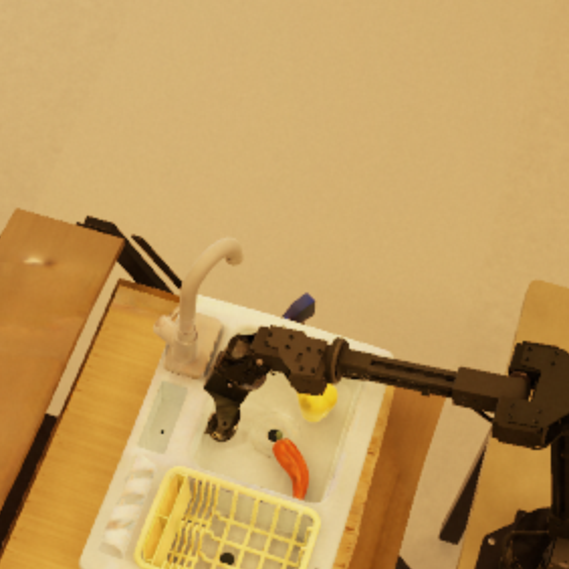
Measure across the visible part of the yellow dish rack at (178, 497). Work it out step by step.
Physical size ≈ 18.3 cm
Edges: (149, 514), (307, 566)
Apparent size = √((307 - 149)² + (566 - 514)²) = 166 px
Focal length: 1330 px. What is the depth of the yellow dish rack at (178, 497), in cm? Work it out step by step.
Distance = focal length × physical size / apparent size = 1330 × 18.3 / 166 = 146.6 cm
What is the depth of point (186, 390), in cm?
157.5
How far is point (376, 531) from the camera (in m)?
1.58
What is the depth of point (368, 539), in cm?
157.3
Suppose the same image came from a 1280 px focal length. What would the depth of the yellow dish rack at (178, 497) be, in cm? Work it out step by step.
Distance = focal length × physical size / apparent size = 1280 × 18.3 / 166 = 141.1 cm
